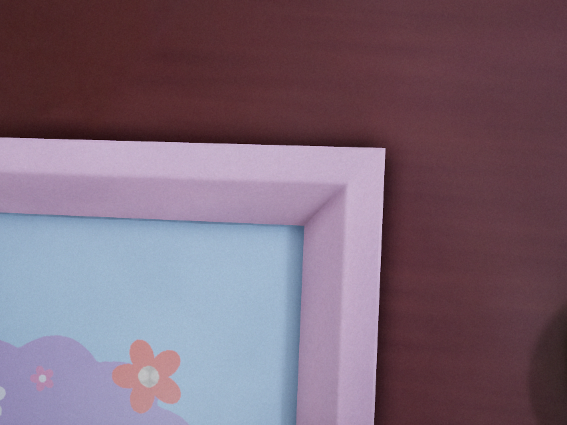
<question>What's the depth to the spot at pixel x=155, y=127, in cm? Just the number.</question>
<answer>12.6</answer>
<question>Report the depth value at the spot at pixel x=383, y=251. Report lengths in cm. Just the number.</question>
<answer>12.0</answer>
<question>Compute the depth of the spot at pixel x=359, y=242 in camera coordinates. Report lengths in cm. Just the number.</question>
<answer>10.7</answer>
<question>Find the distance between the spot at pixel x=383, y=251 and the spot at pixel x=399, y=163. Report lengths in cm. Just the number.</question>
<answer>1.7</answer>
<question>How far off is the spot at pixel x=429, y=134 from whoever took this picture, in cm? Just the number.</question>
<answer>11.9</answer>
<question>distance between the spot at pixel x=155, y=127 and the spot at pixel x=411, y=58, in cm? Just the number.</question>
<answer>5.3</answer>
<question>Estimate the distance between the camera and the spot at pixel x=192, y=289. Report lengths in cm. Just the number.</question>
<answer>12.0</answer>
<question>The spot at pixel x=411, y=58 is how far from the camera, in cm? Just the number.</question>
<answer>12.0</answer>
